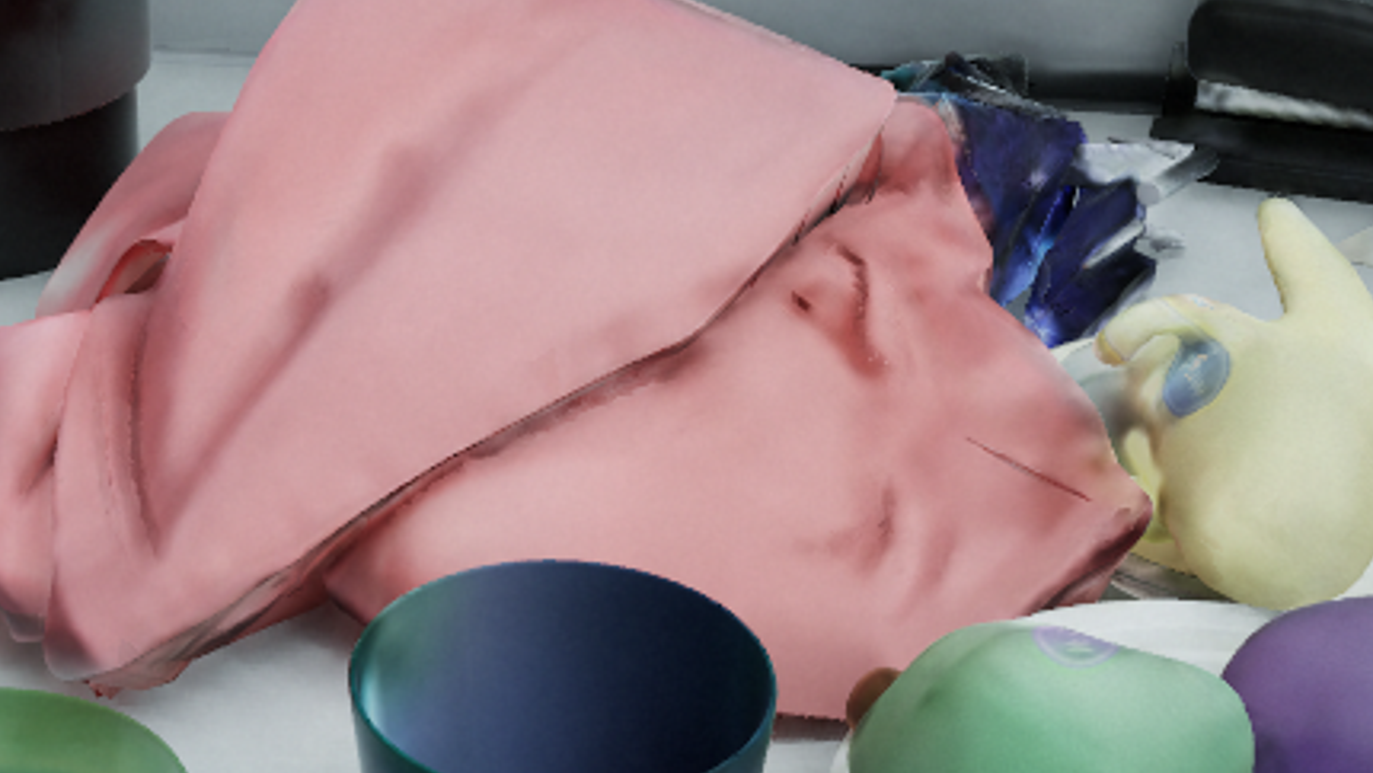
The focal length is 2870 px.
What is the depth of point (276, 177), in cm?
67.5
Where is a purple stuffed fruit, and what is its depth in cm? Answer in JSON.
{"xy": [1365, 697], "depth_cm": 56.0}
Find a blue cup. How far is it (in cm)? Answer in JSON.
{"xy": [474, 701], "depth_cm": 56.1}
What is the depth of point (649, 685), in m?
0.559
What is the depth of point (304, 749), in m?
0.643
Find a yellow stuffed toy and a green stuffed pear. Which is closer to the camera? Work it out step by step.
Yellow stuffed toy: pixel (1189, 423), depth ~ 67.4 cm
Green stuffed pear: pixel (969, 768), depth ~ 52.8 cm
Compare the depths: 52.8 < 67.4
Closer: green stuffed pear
